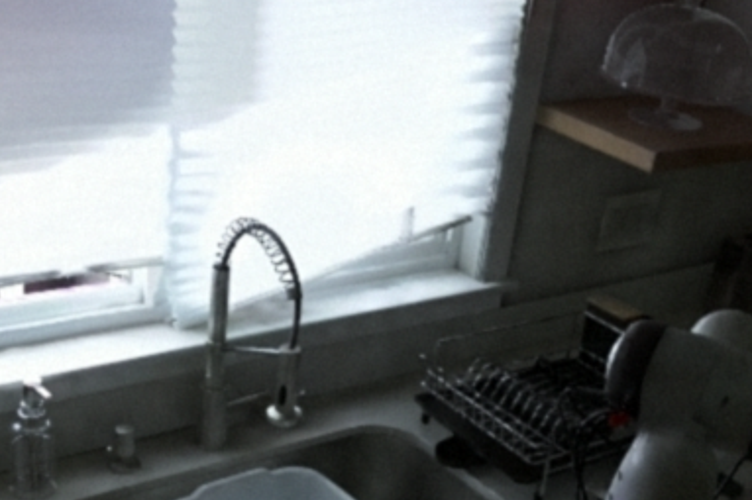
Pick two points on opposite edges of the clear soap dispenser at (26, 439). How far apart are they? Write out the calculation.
Real size ≈ 6.7 cm
Opposite edges: (8, 439), (54, 439)
Size in pixels = 54 − 8 = 46 px
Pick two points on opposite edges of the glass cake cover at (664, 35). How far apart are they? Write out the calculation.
Real size ≈ 24.3 cm
Opposite edges: (618, 26), (751, 52)
Size in pixels = √((751 − 618)² + (52 − 26)²) = 136 px
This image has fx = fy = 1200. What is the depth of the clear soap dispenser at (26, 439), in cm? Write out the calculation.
Distance from the camera = focal length × real size ÷ size in pixels = 1200 × 6.7 ÷ 46 = 174.8 cm
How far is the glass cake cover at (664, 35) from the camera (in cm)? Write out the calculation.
Distance from the camera = focal length × real size ÷ size in pixels = 1200 × 24.3 ÷ 136 = 214.4 cm
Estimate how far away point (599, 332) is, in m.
2.349
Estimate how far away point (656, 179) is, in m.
2.605
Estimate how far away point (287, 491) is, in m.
2.105
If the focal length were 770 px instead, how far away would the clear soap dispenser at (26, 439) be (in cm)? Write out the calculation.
Distance from the camera = focal length × real size ÷ size in pixels = 770 × 6.7 ÷ 46 = 112.2 cm
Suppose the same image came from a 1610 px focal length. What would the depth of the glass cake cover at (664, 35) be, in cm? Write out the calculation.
Distance from the camera = focal length × real size ÷ size in pixels = 1610 × 24.3 ÷ 136 = 287.7 cm
